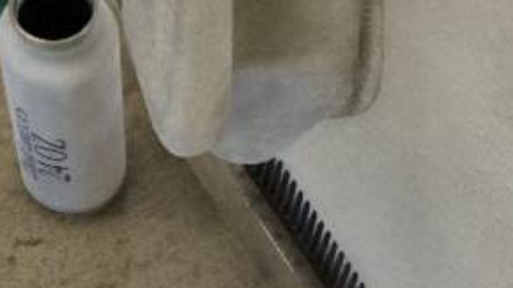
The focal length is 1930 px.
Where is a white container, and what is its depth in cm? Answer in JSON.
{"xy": [87, 161], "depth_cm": 125.7}
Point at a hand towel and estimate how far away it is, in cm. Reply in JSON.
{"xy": [280, 39], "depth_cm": 95.5}
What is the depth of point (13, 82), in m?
1.161
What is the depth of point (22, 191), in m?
1.349
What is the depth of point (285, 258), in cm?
126.7
